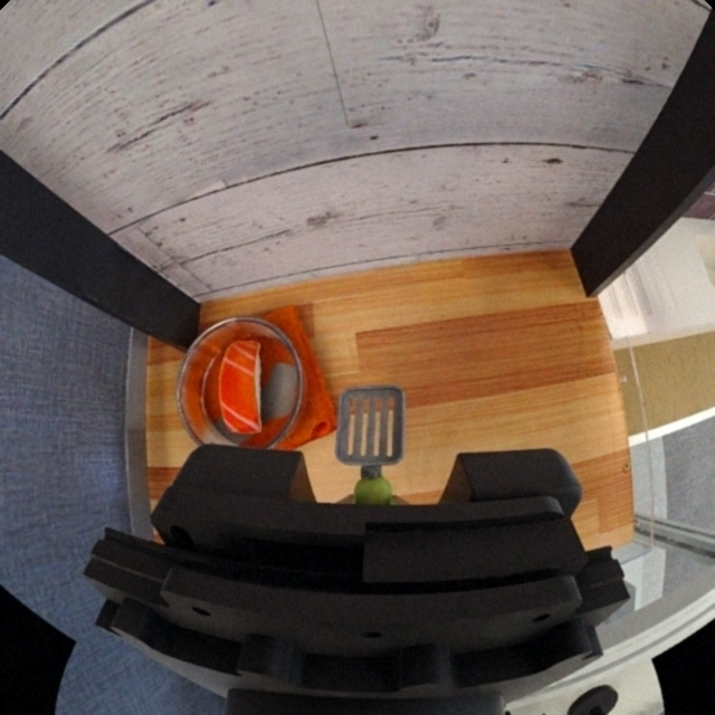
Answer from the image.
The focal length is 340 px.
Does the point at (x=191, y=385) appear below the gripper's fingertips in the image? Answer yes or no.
no
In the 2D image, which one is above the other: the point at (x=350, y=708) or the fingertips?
the fingertips
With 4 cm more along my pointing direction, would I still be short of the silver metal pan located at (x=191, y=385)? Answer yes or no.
yes
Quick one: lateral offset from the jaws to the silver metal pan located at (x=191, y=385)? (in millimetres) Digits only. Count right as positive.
-136
